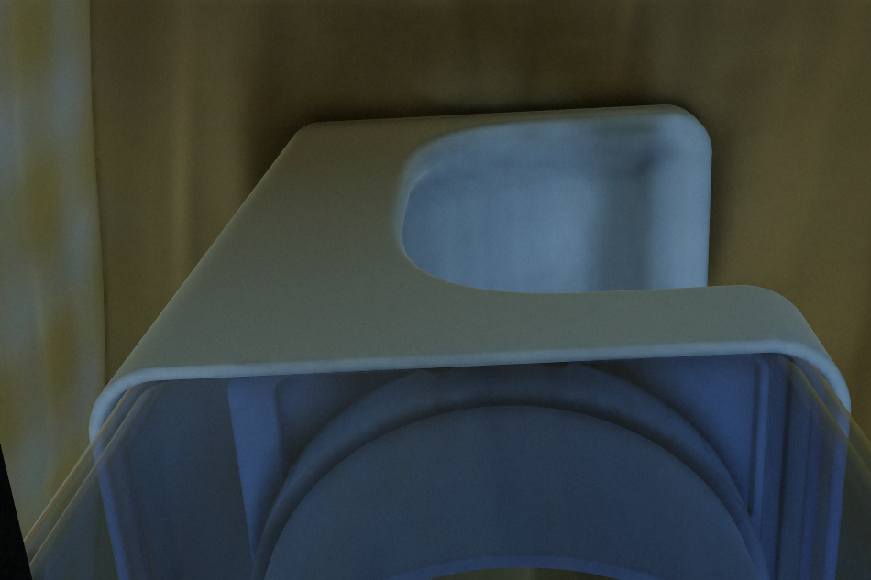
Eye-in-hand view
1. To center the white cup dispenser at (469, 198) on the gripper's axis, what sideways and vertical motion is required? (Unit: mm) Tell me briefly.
It's 4 millimeters left and 49 millimeters down.
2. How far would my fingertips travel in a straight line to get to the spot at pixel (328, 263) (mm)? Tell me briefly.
The spot at pixel (328, 263) is 132 millimeters away.
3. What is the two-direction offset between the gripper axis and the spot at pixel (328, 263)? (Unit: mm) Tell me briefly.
Move 29 millimeters left and 28 millimeters down.
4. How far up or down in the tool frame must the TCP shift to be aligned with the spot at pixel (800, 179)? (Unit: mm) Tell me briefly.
It's 46 millimeters down in the gripper's frame.
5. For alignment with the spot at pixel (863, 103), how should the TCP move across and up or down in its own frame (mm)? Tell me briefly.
Shift 117 millimeters right and 22 millimeters down.
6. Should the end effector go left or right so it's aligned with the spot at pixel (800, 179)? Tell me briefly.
Right, that's it.
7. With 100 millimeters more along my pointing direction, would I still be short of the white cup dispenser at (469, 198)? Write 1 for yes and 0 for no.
1
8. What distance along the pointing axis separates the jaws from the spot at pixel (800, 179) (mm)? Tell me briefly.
271 millimeters more.
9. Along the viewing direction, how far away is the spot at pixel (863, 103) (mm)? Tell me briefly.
Roughly 332 millimeters from the viewpoint.
